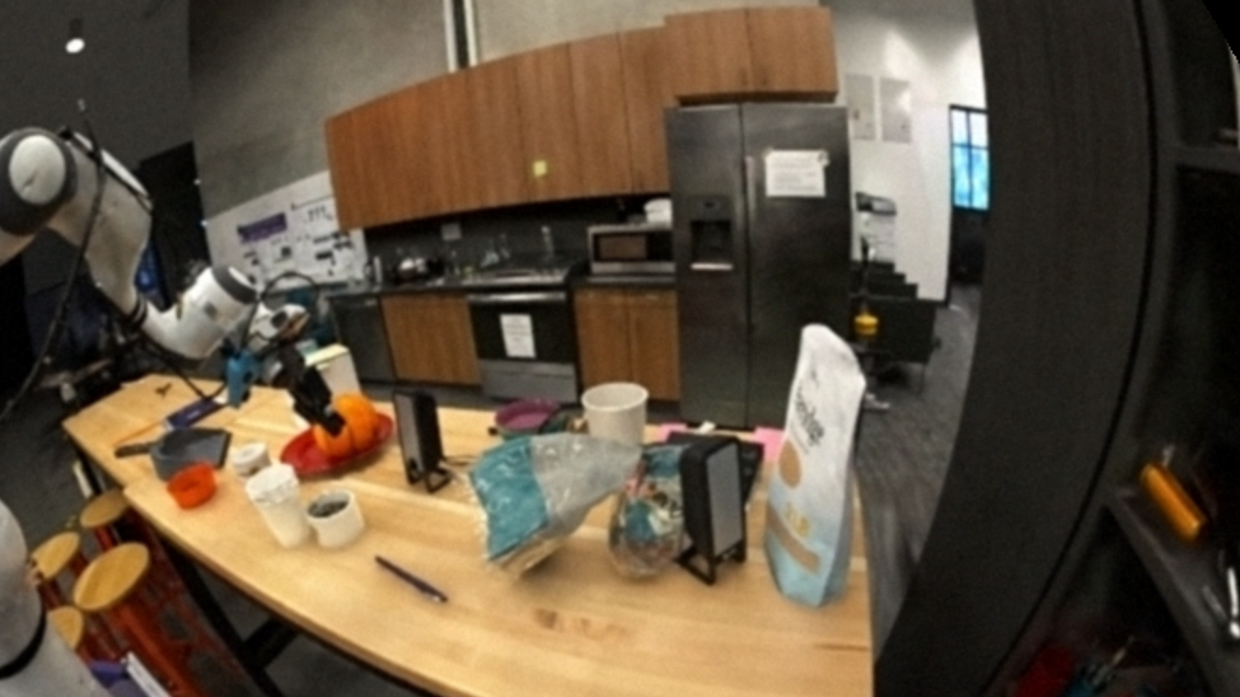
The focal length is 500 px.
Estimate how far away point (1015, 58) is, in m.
0.43
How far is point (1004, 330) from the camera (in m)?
0.62
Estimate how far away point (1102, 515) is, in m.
0.37
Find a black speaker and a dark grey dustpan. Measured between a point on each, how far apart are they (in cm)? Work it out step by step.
Black speaker: pixel (726, 517), depth ≈ 52.4 cm
Dark grey dustpan: pixel (191, 448), depth ≈ 102.6 cm
Gap in the image plane ≈ 119.5 cm
Depth gap = 102.6 - 52.4 = 50.2 cm
Distance = √(gap in the image plane² + depth gap²) = √(119.5² + 50.2²) = 129.6 cm
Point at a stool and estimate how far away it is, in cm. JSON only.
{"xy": [118, 580], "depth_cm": 98.0}
